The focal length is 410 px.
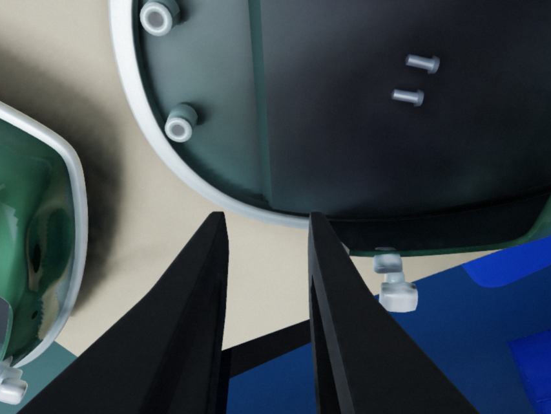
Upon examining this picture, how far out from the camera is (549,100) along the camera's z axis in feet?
0.473

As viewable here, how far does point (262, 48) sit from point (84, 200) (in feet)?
0.309

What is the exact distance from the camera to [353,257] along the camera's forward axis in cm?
23.0

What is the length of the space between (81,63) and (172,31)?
0.055 m

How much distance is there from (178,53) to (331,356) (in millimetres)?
111

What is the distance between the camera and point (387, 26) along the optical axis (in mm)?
127

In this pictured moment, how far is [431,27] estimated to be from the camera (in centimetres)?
12.8

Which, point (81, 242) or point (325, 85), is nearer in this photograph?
point (325, 85)

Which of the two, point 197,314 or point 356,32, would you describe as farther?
point 356,32

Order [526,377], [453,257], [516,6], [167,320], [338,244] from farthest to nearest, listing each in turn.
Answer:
[526,377]
[453,257]
[516,6]
[338,244]
[167,320]

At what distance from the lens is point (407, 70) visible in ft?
0.446

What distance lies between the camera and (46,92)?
172mm

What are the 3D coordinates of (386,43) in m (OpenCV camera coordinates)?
(0.036, -0.052, 0.131)

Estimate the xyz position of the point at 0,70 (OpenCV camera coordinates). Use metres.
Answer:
(-0.110, -0.055, 0.167)

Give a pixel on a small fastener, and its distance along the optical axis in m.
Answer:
(424, 63), 0.130 m

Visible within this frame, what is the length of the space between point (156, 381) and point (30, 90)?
163 mm

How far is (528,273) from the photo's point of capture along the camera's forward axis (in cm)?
66.8

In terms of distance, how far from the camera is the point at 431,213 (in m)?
0.170
